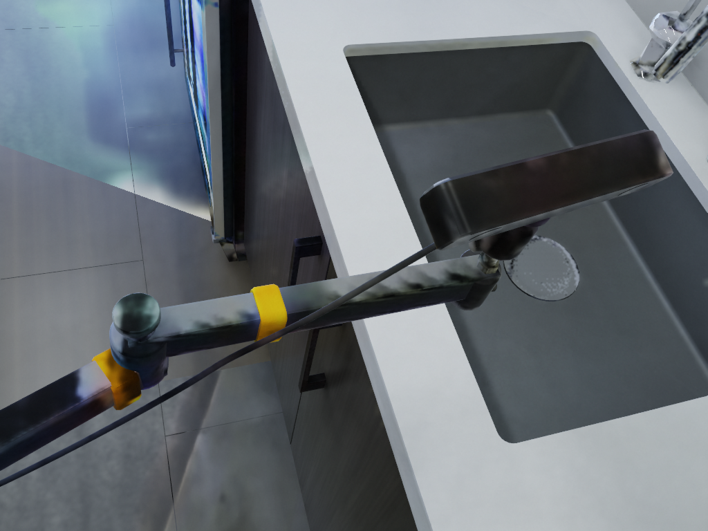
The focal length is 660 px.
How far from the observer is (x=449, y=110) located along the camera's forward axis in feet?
3.480

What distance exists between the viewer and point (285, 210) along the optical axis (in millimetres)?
1023

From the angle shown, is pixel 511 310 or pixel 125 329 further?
pixel 511 310

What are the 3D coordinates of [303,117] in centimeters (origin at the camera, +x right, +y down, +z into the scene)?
(-6.1, -18.0, 80.0)

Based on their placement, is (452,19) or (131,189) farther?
(131,189)

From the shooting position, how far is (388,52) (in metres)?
0.921

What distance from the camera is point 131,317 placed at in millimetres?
358

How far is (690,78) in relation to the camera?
0.956m

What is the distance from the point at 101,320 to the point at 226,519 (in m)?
0.553

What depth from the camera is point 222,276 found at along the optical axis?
166.6 centimetres

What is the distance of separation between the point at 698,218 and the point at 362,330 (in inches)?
19.74

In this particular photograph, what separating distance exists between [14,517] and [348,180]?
1037mm

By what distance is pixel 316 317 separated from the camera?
1.288 ft

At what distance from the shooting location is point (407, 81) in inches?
38.66

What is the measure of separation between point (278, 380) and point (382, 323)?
770 mm

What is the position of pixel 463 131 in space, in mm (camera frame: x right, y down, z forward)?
(179, -219, 1072)

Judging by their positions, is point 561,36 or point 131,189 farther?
point 131,189

